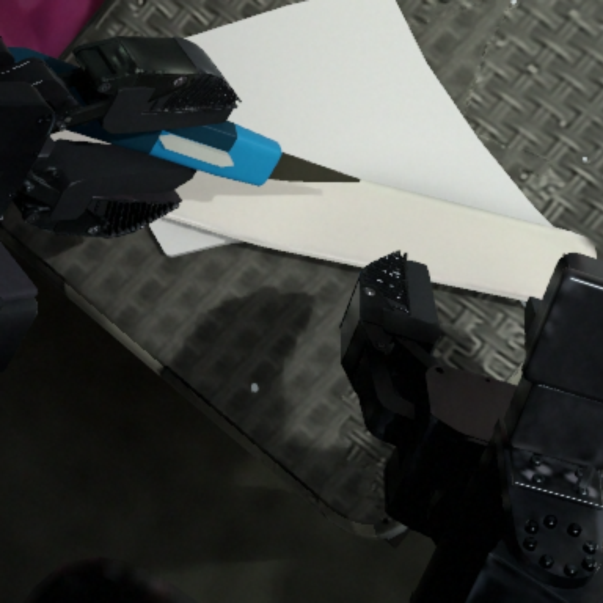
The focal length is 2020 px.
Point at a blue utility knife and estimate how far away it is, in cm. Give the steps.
Position in the image: (220, 148)
Edges: (208, 172), (223, 122)
Apparent size = √((223 − 208)² + (172 − 122)²) = 52 px
Actual size ≈ 2.7 cm
Depth = focal length × actual size ÷ apparent size = 2020 × 2.7 ÷ 52 = 104.9 cm
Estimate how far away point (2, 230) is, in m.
1.08
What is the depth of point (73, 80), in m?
0.92
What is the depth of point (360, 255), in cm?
104.7
